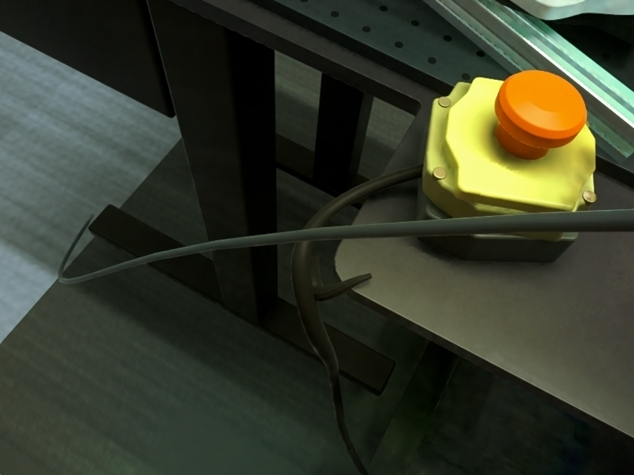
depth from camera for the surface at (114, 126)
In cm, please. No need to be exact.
Maybe 138 centimeters.
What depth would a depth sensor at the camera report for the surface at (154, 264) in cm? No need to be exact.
Maybe 111 centimeters.
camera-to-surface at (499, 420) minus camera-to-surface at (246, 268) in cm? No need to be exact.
It's 26 centimeters farther away.
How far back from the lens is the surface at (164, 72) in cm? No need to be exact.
About 54 centimeters from the camera.
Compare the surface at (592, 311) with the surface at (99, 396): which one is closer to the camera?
Looks like the surface at (592, 311).
